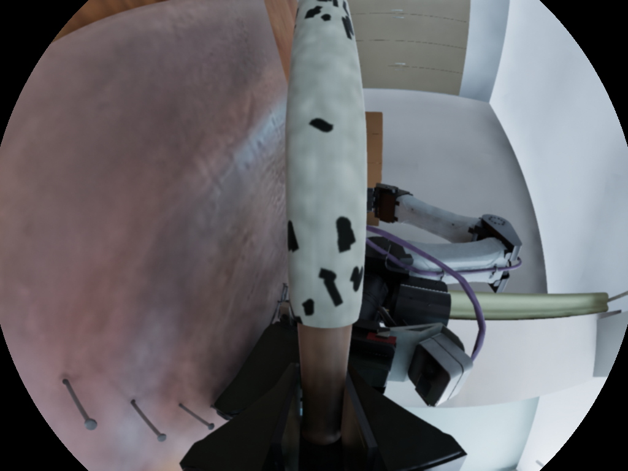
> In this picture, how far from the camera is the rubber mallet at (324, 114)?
6.4 cm.
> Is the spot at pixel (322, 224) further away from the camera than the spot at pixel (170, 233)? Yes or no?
No.
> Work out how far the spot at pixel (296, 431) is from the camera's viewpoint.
7.2 cm.
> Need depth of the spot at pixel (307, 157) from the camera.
6.6 cm.
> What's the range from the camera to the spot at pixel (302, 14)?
6.4 cm.
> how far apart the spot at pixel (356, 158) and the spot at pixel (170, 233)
8.8 cm.
